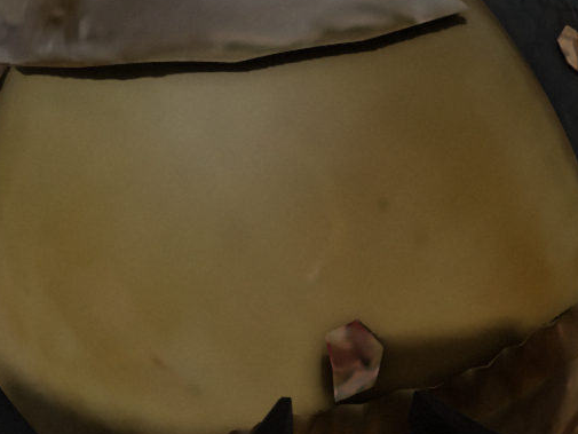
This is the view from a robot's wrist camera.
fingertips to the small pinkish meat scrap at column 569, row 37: Right: 13 centimeters, then up: 15 centimeters, then forward: 5 centimeters
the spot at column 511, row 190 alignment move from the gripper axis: Right: 6 centimeters, then up: 6 centimeters
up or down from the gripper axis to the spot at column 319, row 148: Up
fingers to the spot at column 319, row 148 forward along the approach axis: 3 centimeters
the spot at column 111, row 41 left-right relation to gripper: Left
